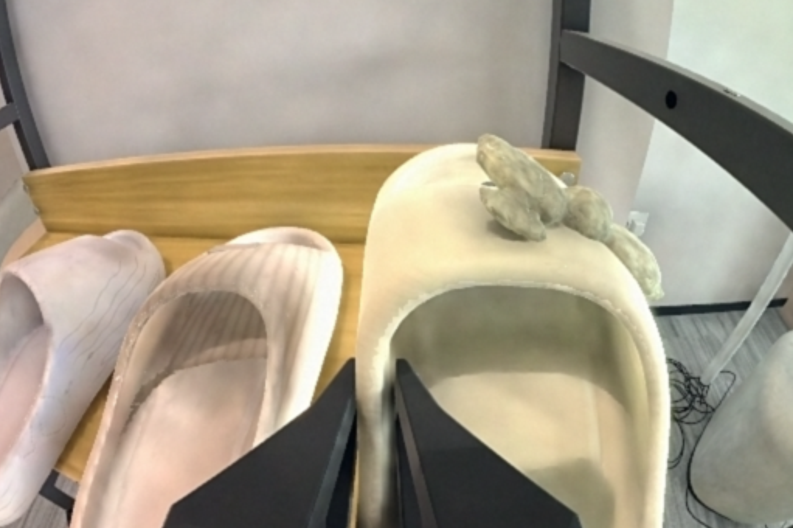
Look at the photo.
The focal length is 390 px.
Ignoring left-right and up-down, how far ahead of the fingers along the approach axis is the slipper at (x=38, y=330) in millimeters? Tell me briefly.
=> The slipper at (x=38, y=330): 74 mm.
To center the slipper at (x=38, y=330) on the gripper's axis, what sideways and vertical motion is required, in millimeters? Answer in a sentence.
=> Shift 257 mm left and 61 mm down.
